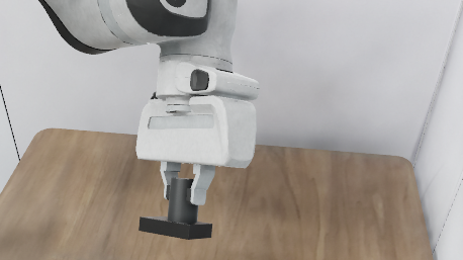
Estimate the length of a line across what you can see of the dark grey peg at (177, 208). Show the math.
Actual size ≈ 6.9 cm
Edges: (173, 237), (183, 178)
Apparent size = √((183 − 173)² + (237 − 178)²) = 60 px
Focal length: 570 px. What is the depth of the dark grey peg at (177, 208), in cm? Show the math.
Depth = focal length × actual size ÷ apparent size = 570 × 6.9 ÷ 60 = 65.5 cm
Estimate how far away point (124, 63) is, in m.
0.99
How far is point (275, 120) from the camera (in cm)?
102.4
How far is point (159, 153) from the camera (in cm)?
69.2
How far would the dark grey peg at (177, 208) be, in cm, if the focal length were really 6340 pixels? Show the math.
Depth = focal length × actual size ÷ apparent size = 6340 × 6.9 ÷ 60 = 729.1 cm
